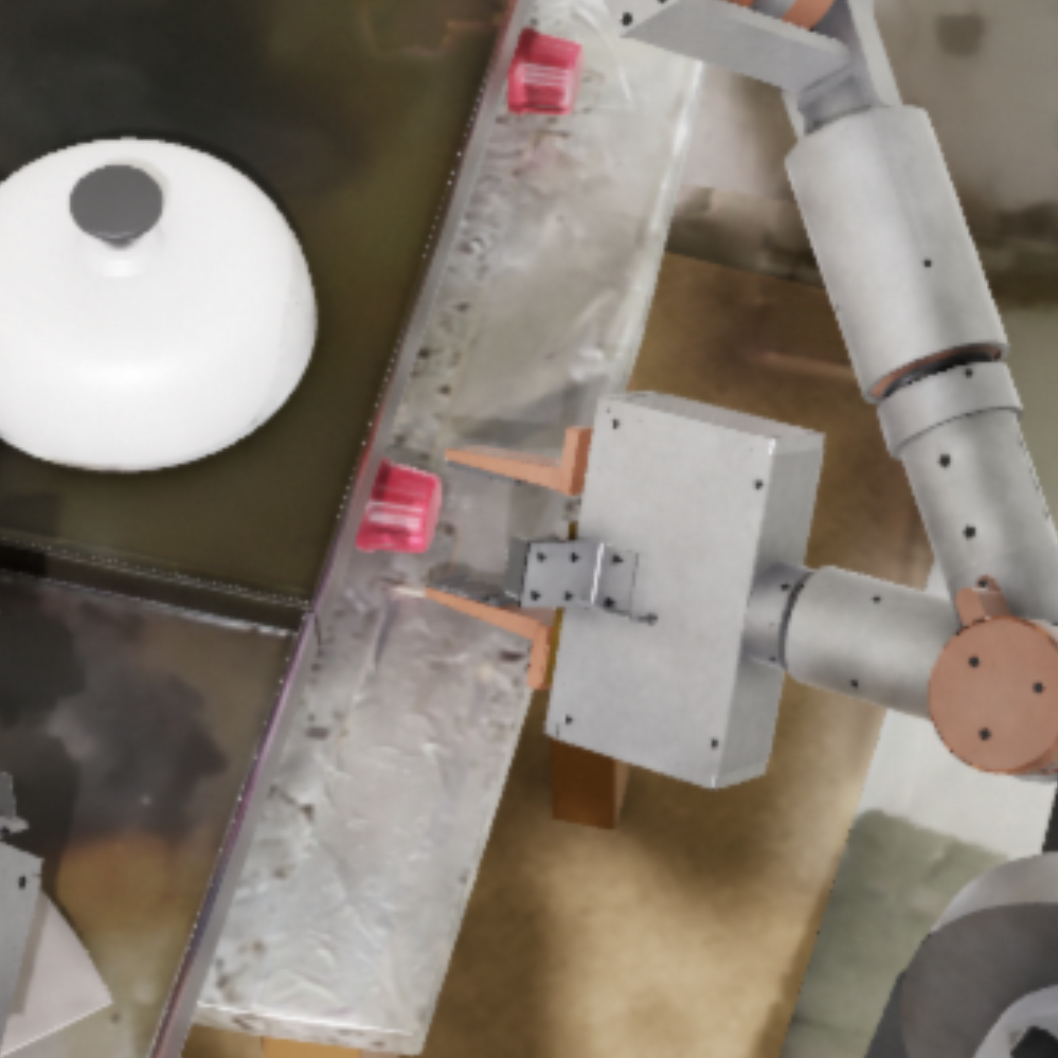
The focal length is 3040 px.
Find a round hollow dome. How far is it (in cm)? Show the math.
Location: (61, 357)
Endpoints: (128, 139), (128, 469)
Span in the image = 469 - 139 = 330 px
Actual span: about 14.8 cm
Depth = focal length * actual span / span in the image = 3040 * 14.8 / 330 = 136.3 cm
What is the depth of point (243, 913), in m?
1.237
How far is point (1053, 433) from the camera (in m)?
2.303
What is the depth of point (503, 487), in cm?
136.2
